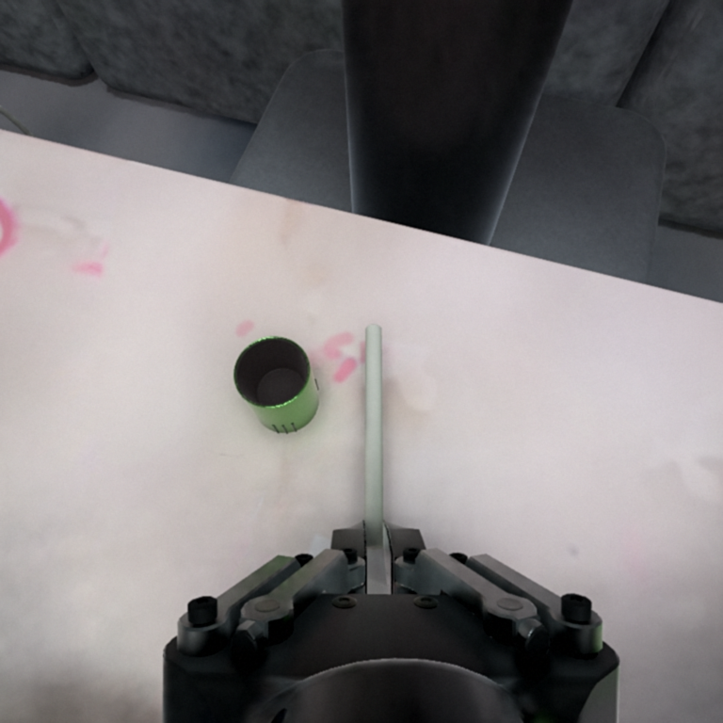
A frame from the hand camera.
Where along the depth axis is the pale grey-green stick at column 376, row 335, counting from the camera (mm)? Tell me briefly.
Around 260 millimetres.

How far into the scene is the green cylindrical container at column 266, row 372, counting from the camera (mm)? Tell me briefly.
Estimated at 277 millimetres.

How far off is the point at column 190, row 17 from whoever took this picture (mm)? Tell me briefly.
I'd estimate 781 millimetres.

Is the point at column 374, row 617 less than 70 millimetres out from the lens?
no

Checking: how far is the green cylindrical container at column 266, row 372 from the pale grey-green stick at column 376, row 335 (mm)? Tell me briefly.
approx 61 millimetres

Measure the point at column 400, row 158 to the point at column 374, row 617, straight line. Use mm. Tell me briefly.
The distance is about 294 millimetres.

